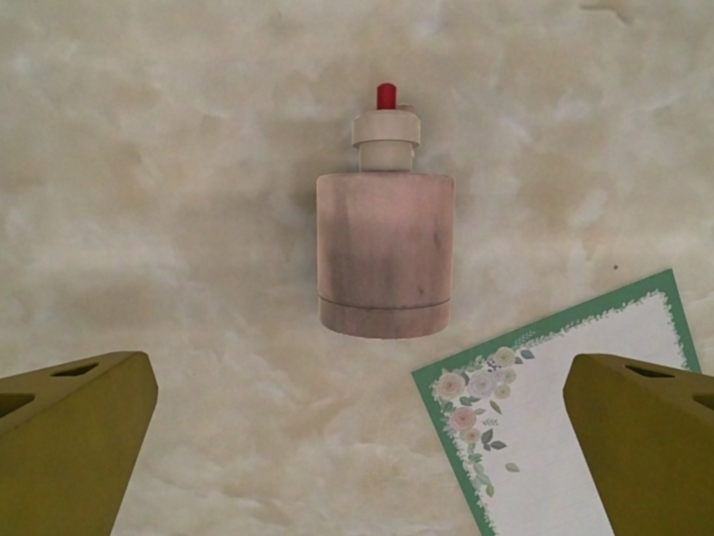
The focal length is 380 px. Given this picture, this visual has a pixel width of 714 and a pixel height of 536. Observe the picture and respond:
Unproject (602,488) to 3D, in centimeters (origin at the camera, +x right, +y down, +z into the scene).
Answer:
(4.7, 4.2, 7.4)

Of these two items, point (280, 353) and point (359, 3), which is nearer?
point (359, 3)

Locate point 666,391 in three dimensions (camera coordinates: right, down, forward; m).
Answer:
(0.049, 0.020, 0.062)

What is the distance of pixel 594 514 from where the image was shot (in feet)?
0.84

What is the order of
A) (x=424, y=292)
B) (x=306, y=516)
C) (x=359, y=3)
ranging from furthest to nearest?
(x=306, y=516), (x=359, y=3), (x=424, y=292)

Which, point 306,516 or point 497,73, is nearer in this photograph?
point 497,73

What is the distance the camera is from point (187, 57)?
205 millimetres

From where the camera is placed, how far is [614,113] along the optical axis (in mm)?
213

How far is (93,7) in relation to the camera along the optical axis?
7.86 inches

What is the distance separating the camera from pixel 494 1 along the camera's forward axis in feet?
0.66

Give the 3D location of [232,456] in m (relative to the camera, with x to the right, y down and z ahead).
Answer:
(-0.080, 0.121, 0.247)

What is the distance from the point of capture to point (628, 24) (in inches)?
8.09

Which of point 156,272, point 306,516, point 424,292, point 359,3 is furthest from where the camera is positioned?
point 306,516

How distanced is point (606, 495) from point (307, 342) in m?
0.18

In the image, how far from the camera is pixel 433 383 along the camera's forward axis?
0.24m

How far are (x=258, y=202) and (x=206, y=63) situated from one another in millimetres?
78

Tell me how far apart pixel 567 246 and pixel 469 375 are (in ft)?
0.32

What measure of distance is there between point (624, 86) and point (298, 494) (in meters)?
0.31

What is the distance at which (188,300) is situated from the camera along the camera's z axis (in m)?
0.23

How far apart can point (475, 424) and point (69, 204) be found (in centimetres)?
27.5

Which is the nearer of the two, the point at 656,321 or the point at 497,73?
the point at 497,73

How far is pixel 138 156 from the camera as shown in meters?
0.21

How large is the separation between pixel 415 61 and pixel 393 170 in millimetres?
96
